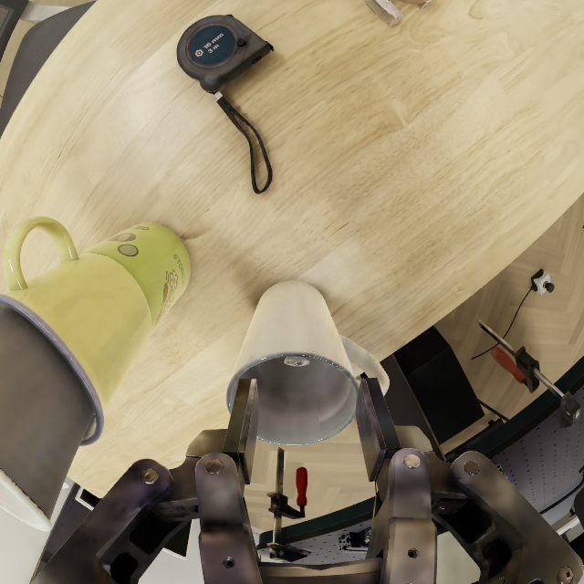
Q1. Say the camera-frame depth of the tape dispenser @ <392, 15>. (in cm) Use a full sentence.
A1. The z-distance from the camera to the tape dispenser @ <392, 15> is 16.1 centimeters.

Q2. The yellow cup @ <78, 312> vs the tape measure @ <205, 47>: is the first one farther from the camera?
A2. no

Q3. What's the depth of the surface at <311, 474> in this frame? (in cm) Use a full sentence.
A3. From where the picture was taken, the surface at <311, 474> is about 147.9 centimeters away.

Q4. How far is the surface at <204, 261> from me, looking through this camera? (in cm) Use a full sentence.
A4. The surface at <204, 261> appears at a camera distance of 27.0 centimeters.

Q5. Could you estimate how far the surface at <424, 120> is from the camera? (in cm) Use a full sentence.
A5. In camera coordinates, the surface at <424, 120> has a depth of 21.7 centimeters.

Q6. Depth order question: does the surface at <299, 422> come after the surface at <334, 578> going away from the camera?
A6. yes

